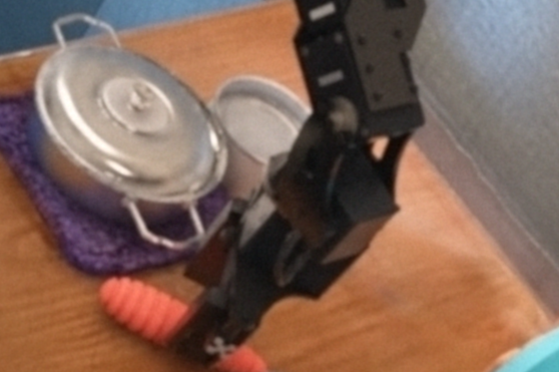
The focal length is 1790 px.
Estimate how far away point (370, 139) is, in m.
0.743
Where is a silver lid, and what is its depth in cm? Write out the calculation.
Location: (154, 116)
Opposite edges: (44, 64), (206, 172)
Apparent size = √((206 - 44)² + (172 - 64)²) = 195 px
Physical size ≈ 9.5 cm
Distance from the camera = focal length · physical size / apparent size = 1790 · 9.5 / 195 = 87.2 cm
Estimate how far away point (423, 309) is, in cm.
99.5
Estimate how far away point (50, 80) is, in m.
0.879
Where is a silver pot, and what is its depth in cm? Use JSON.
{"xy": [87, 186], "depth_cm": 87.3}
